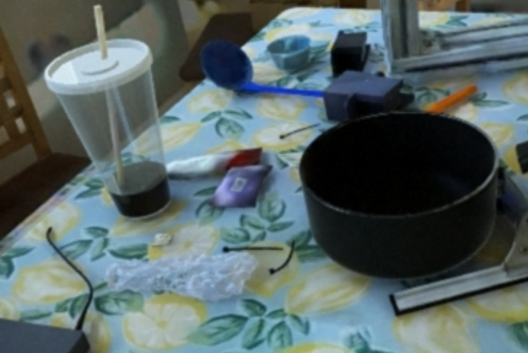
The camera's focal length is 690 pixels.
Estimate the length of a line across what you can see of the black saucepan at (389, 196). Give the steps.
True size ≈ 19.5 cm
Endpoints: (307, 213), (506, 174)
Size in pixels = sqrt((506 - 307)^2 + (213 - 174)^2) = 203 px
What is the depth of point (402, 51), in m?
0.941
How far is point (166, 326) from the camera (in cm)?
63.3
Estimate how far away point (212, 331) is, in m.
0.619
